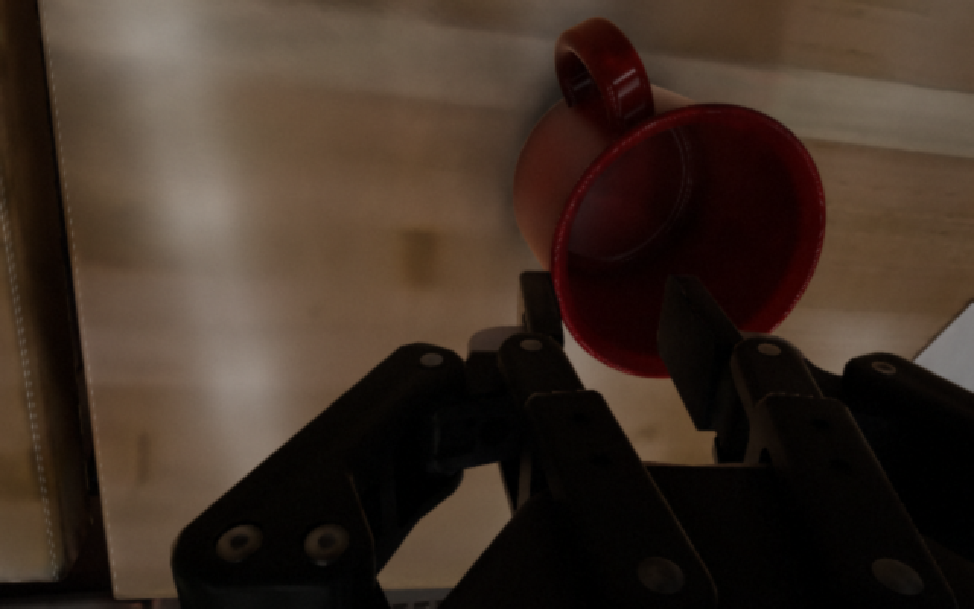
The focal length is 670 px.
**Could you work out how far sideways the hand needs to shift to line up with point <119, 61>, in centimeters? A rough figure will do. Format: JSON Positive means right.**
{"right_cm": -15}

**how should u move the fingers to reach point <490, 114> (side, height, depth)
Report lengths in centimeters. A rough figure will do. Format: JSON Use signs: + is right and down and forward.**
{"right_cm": -3, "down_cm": -3, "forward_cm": 11}

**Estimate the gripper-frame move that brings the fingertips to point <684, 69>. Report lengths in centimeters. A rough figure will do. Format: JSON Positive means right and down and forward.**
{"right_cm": 5, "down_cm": -4, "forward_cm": 12}

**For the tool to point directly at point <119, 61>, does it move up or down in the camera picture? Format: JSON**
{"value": "up"}

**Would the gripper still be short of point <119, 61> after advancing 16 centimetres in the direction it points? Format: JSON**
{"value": false}

